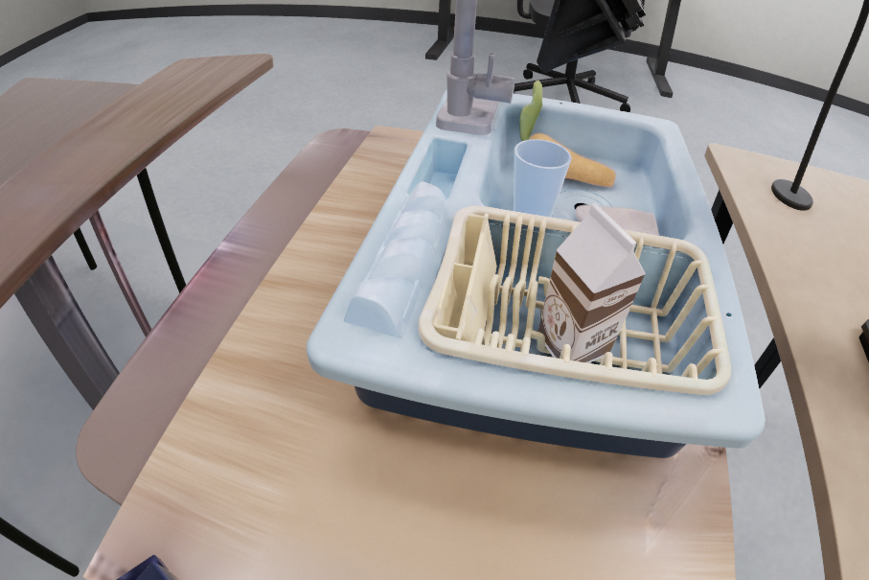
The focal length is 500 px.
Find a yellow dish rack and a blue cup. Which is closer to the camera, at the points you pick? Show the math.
Yellow dish rack: pixel (445, 320), depth ≈ 30.6 cm
Blue cup: pixel (532, 189), depth ≈ 41.2 cm
Comparison: 30.6 < 41.2
Closer to the camera: yellow dish rack
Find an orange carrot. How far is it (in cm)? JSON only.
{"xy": [594, 174], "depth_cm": 49.6}
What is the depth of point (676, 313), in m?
0.357
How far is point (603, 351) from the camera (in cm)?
31.6
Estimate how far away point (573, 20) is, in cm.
36.9
